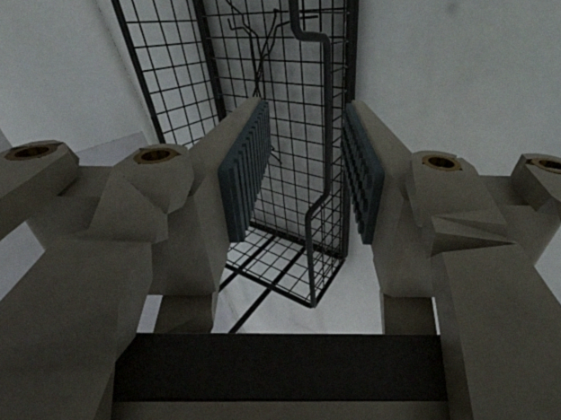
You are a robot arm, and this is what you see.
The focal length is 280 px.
> how far is the hand from pixel column 283, row 68 at the finger tips
About 10.1 cm.
> How far apart are the jaw tips and pixel column 124, row 149?
About 25.6 cm.
